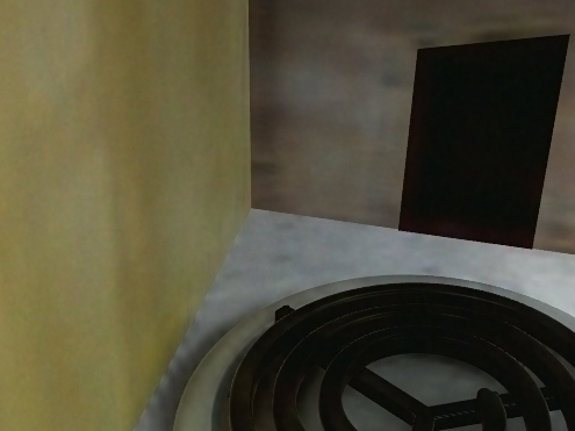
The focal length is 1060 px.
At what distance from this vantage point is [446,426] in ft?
0.914

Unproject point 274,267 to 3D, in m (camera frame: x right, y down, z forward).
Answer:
(-0.004, 0.017, 0.354)

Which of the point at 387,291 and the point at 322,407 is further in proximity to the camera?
the point at 387,291

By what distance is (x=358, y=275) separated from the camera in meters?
0.350

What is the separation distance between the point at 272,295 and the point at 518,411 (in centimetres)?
9.3

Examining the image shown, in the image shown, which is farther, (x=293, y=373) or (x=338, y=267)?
(x=338, y=267)

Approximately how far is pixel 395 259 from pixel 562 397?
0.314 ft

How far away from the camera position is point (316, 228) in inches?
14.73

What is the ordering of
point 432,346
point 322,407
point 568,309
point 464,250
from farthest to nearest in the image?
point 464,250
point 568,309
point 432,346
point 322,407

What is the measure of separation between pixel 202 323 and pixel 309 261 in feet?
0.155

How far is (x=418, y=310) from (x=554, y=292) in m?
0.063

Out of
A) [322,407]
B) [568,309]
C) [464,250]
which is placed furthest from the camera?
[464,250]

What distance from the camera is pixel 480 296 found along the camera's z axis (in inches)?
12.21

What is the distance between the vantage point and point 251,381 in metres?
0.279

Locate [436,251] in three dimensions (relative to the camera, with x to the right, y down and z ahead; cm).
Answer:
(5.1, 1.2, 36.2)

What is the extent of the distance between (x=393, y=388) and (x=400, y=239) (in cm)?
9.2

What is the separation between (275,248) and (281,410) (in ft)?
0.336

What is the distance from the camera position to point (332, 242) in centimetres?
36.7

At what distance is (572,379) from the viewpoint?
0.279 meters

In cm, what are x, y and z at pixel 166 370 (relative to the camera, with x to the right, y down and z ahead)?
(-3.5, 4.5, 31.0)

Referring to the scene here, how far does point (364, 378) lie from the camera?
0.289m

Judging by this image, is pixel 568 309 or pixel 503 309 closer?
pixel 503 309

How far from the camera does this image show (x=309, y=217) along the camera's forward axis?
38.0cm
